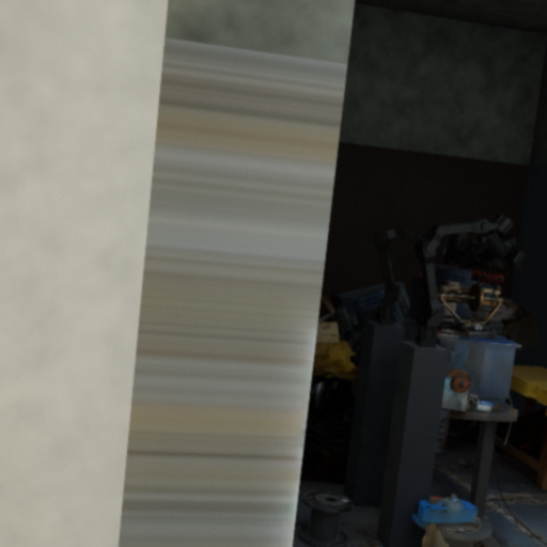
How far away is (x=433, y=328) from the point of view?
3.04 m

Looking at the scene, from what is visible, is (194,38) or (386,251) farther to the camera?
(386,251)

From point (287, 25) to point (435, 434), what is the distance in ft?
5.50

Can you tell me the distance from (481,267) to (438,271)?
1.372 ft

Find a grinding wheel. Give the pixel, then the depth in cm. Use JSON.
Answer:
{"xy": [462, 380], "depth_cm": 313.8}

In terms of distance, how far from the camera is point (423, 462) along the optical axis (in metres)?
3.06

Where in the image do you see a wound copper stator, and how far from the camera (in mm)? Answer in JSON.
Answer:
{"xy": [483, 278], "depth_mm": 3245}

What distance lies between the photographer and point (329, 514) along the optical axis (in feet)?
10.02

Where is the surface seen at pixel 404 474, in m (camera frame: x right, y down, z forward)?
(0.503, 0.774, 3.047)

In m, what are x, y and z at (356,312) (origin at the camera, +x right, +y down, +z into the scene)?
(0.480, 0.226, 4.591)

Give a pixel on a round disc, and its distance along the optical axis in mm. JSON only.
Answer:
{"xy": [477, 296], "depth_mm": 3449}

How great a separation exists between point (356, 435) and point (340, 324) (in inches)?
44.84

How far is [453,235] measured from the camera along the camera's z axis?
133.13 inches

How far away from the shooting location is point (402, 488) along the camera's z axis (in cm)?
305.2

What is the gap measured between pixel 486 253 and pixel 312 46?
1367mm

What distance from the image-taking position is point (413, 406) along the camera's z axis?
118.91 inches

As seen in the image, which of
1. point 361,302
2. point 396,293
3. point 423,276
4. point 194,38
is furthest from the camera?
point 361,302

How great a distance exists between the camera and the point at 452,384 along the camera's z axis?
3.14 m

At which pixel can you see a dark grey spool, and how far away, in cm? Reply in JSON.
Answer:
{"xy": [321, 514], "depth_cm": 305.8}

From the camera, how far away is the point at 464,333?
11.138 ft

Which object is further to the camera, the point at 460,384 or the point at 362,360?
the point at 362,360
